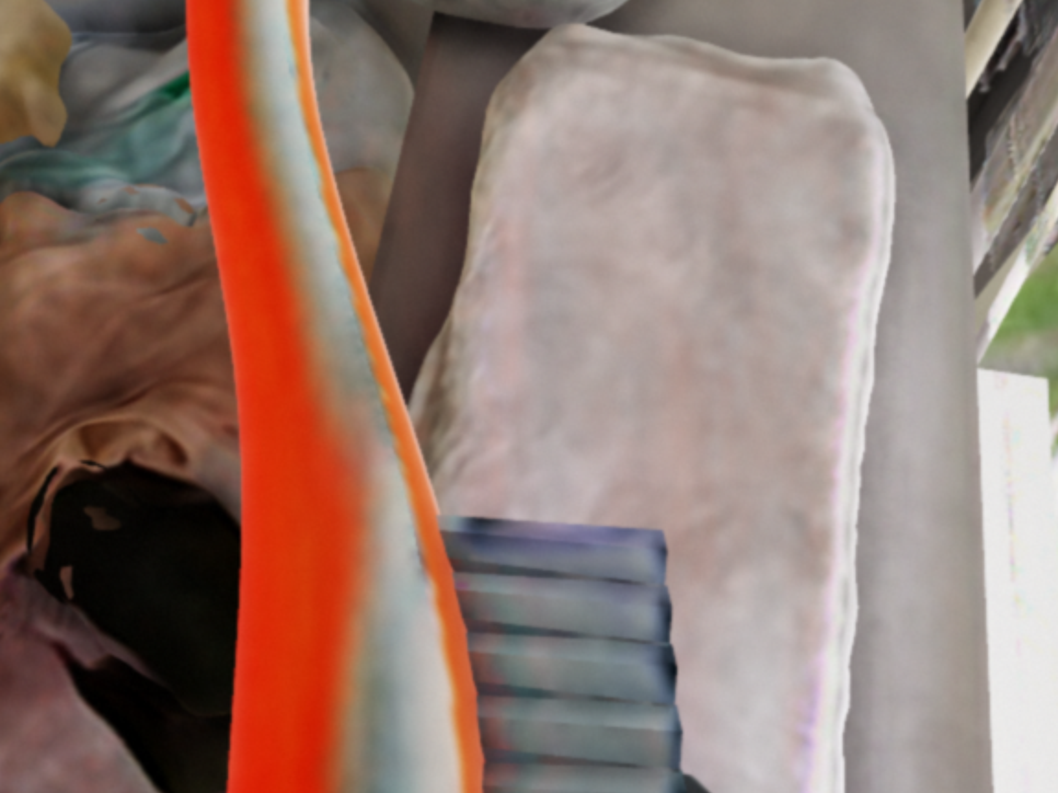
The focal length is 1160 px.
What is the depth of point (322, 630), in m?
0.103
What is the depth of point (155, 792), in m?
0.318
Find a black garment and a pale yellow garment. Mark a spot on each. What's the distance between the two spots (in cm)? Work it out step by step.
Black garment: pixel (161, 620), depth ~ 30.9 cm
Pale yellow garment: pixel (6, 43), depth ~ 34.9 cm
Difference across the image ~ 17.5 cm
Depth difference = 34.9 - 30.9 = 4.0 cm
Straight-line distance = sqrt(difference across the image**2 + depth difference**2) = sqrt(17.5**2 + 4.0**2) = 18.0 cm
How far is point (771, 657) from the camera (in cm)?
21.3
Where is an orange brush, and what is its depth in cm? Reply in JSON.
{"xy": [470, 784], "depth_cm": 10.1}
